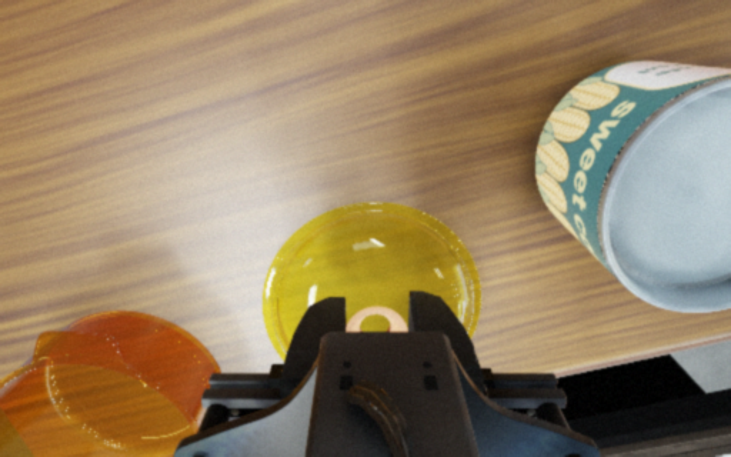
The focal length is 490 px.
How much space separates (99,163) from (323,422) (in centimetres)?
14.6

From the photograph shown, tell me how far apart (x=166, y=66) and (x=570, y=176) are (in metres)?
0.14

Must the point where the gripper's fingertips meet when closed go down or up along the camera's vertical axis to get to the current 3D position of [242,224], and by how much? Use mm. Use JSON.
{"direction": "up", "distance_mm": 35}

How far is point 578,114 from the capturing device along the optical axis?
0.511ft

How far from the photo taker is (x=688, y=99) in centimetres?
11.9

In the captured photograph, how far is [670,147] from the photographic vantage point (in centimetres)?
13.2

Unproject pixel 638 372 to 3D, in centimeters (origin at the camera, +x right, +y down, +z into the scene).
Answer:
(29.4, 15.4, 53.2)

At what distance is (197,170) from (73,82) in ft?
0.17

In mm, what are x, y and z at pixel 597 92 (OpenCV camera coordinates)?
(73, -43, 155)

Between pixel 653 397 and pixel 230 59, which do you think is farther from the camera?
pixel 653 397

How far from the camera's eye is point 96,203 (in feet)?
0.62

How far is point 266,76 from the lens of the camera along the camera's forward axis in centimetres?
17.2

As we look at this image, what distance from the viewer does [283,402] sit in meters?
0.12

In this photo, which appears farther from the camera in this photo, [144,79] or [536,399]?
[144,79]

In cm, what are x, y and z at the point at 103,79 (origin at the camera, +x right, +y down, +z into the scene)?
(-9.2, -5.2, 17.3)

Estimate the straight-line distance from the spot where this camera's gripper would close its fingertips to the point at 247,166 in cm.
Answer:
7.5

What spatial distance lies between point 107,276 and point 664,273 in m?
0.20

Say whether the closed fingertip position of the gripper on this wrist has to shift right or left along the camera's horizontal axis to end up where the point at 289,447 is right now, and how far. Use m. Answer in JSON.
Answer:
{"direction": "left", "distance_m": 0.022}

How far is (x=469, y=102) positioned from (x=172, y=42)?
10.4 centimetres

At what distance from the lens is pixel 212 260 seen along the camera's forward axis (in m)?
0.20

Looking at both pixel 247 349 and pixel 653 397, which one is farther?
pixel 653 397

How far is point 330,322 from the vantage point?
16.0 cm

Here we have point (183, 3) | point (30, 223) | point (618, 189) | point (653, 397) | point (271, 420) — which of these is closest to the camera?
point (271, 420)

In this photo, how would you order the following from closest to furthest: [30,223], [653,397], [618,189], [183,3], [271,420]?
1. [271,420]
2. [618,189]
3. [183,3]
4. [30,223]
5. [653,397]

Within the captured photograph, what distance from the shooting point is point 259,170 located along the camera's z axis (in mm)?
185

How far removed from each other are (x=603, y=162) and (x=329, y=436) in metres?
0.10

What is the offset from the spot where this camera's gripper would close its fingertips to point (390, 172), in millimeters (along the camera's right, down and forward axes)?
(5, -55, 3)
